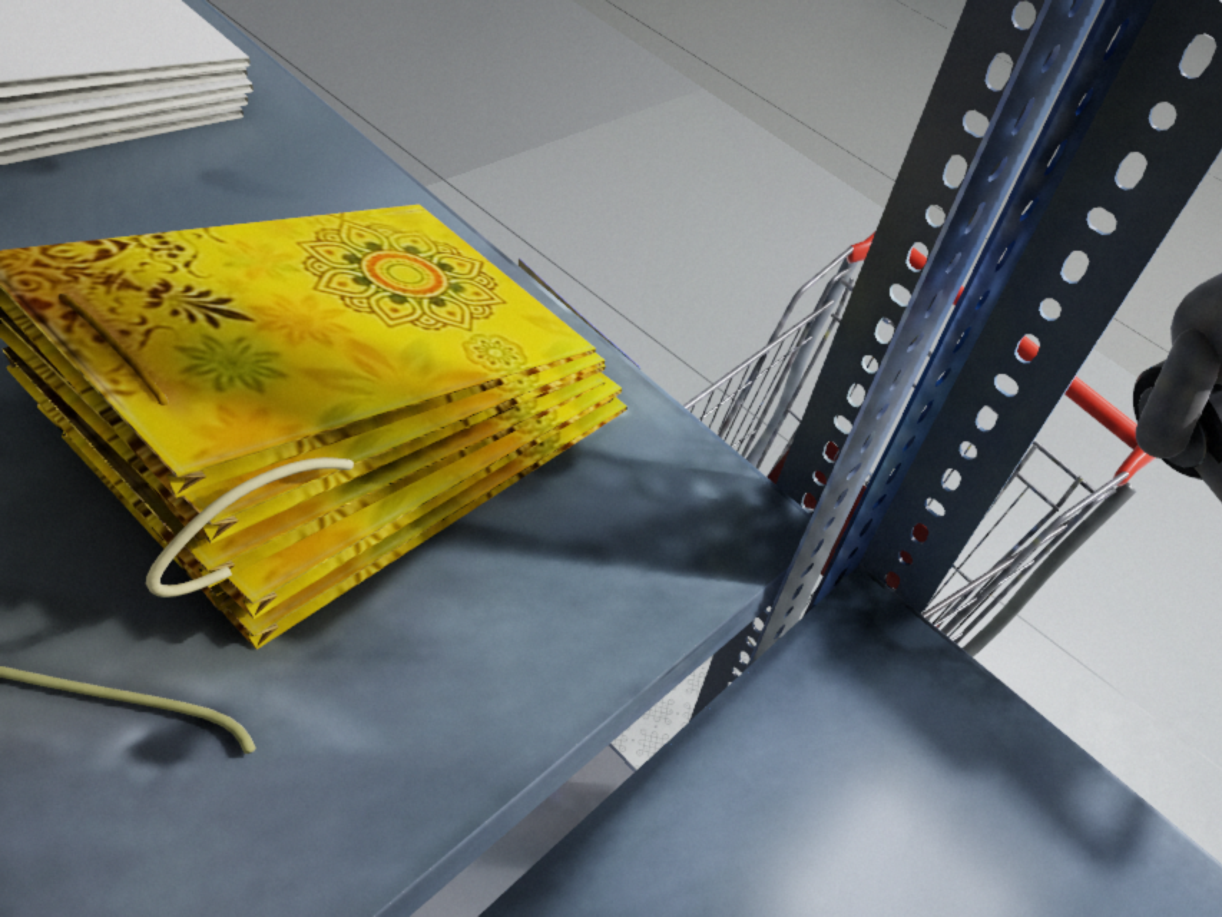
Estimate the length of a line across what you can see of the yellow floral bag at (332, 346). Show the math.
Physical span: about 21.1 cm
Edge pixels: (64, 376), (562, 321)
Span in pixels = sqrt((562 - 64)^2 + (376 - 321)^2) = 501 px
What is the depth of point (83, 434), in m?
0.37
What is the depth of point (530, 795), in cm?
37.8
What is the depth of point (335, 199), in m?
0.56
